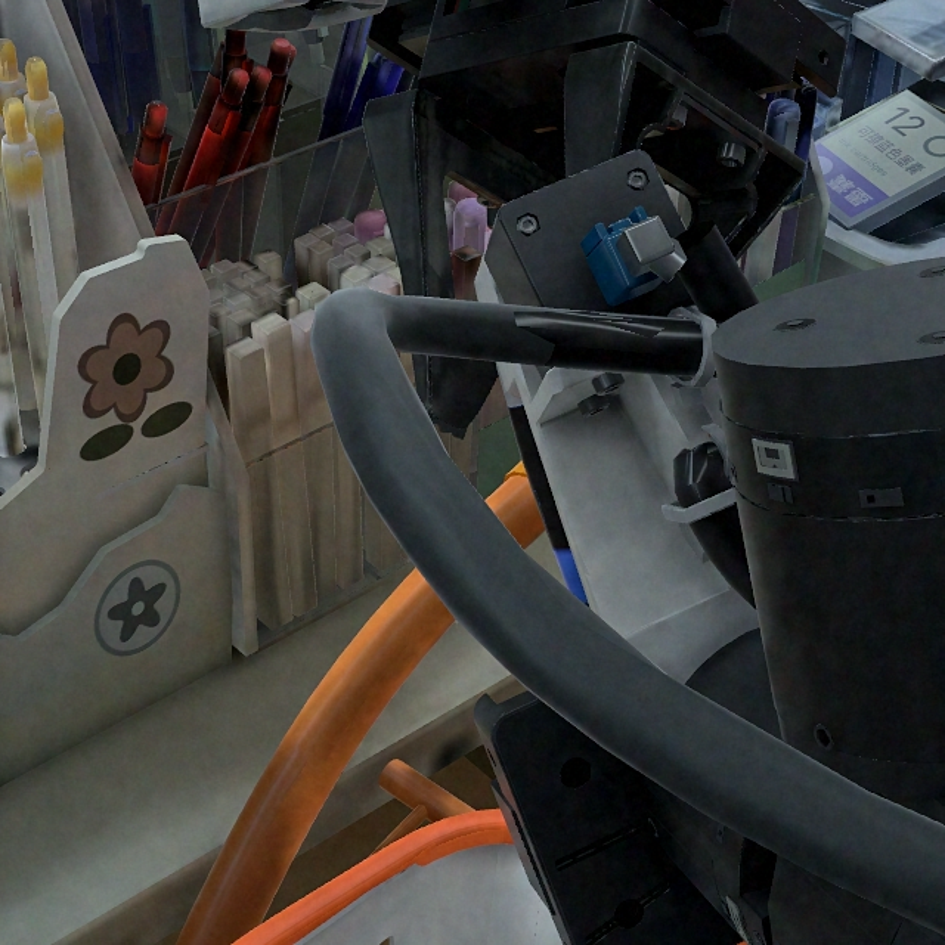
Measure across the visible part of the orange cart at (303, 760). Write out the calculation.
Real size: about 2.2 cm
Edges: (279, 745), (336, 782)
Apparent size = sqrt((336 - 279)^2 + (782 - 745)^2) = 68 px
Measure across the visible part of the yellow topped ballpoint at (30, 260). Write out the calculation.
Real size: about 1.2 cm
Edges: (16, 263), (52, 258)
Apparent size = sqrt((52 - 16)^2 + (263 - 258)^2) = 36 px
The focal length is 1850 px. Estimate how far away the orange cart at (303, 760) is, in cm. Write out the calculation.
Depth = focal length * real size / apparent size = 1850 * 2.2 / 68 = 59.9 cm
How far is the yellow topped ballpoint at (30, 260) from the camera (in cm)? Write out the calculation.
Depth = focal length * real size / apparent size = 1850 * 1.2 / 36 = 61.7 cm
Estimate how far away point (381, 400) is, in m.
0.205
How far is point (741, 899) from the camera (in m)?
0.297
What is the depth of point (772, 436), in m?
0.232
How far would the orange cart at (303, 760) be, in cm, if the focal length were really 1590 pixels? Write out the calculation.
Depth = focal length * real size / apparent size = 1590 * 2.2 / 68 = 51.4 cm
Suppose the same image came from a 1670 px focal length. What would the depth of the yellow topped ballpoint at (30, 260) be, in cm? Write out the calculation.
Depth = focal length * real size / apparent size = 1670 * 1.2 / 36 = 55.7 cm
